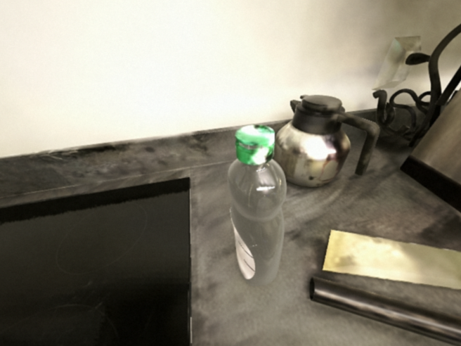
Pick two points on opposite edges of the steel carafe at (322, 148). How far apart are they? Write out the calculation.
True span ≈ 19.6 cm
Opposite edges: (308, 187), (340, 99)
Apparent span = √((340 − 308)² + (187 − 99)²) = 94 px
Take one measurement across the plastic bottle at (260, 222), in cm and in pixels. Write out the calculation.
True span ≈ 5.4 cm
Opposite edges: (232, 222), (283, 222)
Apparent span = 283 − 232 = 51 px
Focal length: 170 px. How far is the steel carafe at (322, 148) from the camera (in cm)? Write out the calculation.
Depth = focal length × true span ÷ apparent span = 170 × 19.6 ÷ 94 = 35.4 cm
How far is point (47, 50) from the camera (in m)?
0.30
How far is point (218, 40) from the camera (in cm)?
34.5
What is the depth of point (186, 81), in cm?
37.6
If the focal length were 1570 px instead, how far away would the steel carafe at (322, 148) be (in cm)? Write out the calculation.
Depth = focal length × true span ÷ apparent span = 1570 × 19.6 ÷ 94 = 327.4 cm
